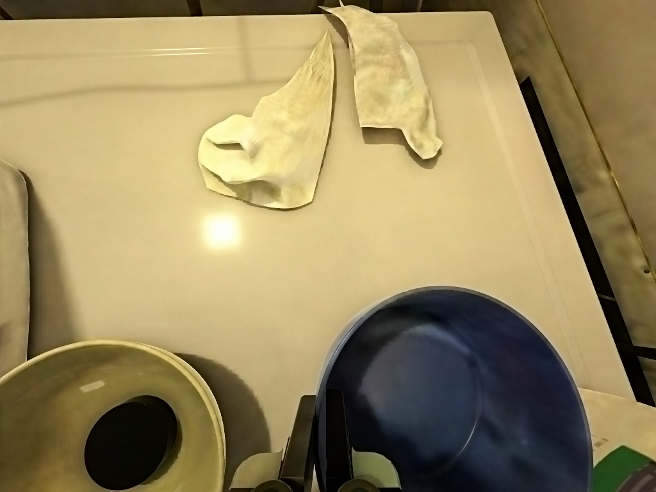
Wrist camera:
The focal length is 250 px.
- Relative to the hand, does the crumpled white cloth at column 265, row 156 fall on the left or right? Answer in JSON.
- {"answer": "left"}
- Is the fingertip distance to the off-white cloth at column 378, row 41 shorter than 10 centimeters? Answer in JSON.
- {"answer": false}
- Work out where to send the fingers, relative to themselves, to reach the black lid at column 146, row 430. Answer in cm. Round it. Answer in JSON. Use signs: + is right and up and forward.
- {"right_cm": -12, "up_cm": -6, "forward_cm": 5}
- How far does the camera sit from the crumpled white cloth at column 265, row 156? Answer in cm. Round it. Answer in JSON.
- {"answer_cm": 19}
